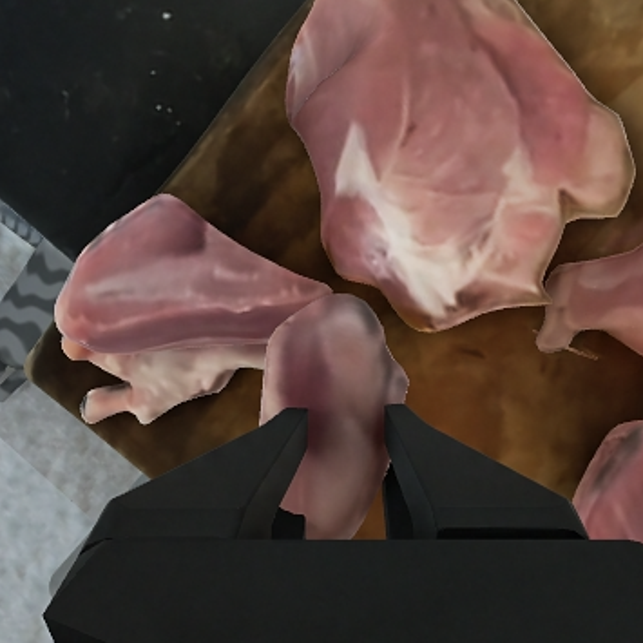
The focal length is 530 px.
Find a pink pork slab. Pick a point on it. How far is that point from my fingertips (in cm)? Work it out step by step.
Where the fingertips would meet: pixel (348, 412), depth ≈ 14.4 cm
Pink pork slab: pixel (466, 201), depth ≈ 17.5 cm
Ahead = object depth - fingertip depth = 17.5 - 14.4 = 3.1 cm
Right of the fingertips ≈ 3.8 cm
Down from the fingertips ≈ -6.7 cm
Straight-line distance = sqrt(ahead^2 + right^2 + down^2) = sqrt(3.1^2 + 3.8^2 + (-6.7)^2) = 8.3 cm
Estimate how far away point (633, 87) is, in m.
0.201
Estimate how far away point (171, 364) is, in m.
0.196
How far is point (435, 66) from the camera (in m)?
0.173
